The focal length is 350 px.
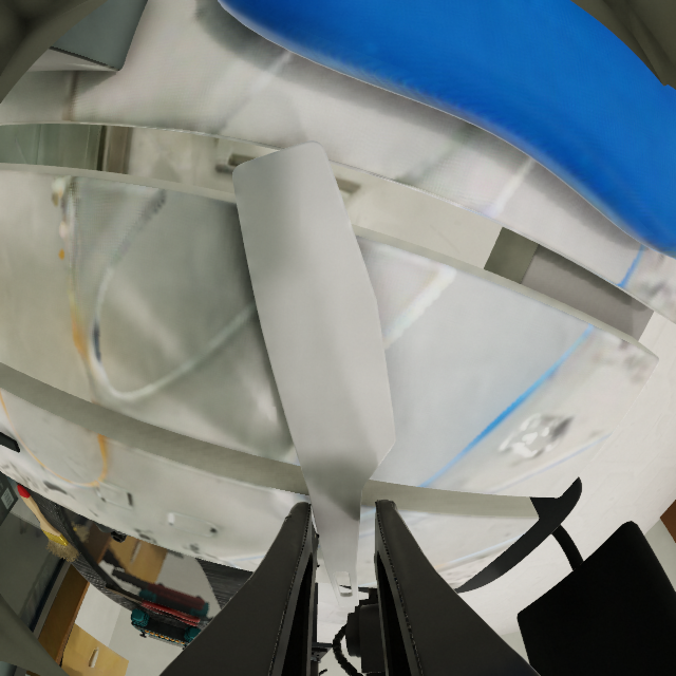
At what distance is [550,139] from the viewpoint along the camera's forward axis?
4.5cm

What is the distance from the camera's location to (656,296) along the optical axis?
0.250 feet

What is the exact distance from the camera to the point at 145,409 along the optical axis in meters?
0.092

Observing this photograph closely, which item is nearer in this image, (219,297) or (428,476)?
(219,297)

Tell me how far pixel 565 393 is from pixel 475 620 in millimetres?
74

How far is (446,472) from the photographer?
103 mm

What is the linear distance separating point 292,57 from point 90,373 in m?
0.098

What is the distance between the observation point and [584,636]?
369mm

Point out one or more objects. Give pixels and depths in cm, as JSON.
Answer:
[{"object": "black teal electronic gadget", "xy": [182, 639], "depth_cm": 51.0}]

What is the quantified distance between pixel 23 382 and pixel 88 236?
0.269ft

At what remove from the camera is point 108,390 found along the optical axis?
0.089m

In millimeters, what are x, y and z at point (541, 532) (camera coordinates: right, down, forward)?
(413, 396, 552)

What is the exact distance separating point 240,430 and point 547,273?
102mm

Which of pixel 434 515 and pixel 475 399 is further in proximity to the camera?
pixel 434 515

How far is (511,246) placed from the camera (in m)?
0.103

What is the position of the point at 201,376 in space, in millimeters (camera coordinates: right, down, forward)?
(-36, 10, 86)

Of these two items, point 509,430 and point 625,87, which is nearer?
point 625,87

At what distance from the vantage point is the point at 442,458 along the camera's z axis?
0.330ft
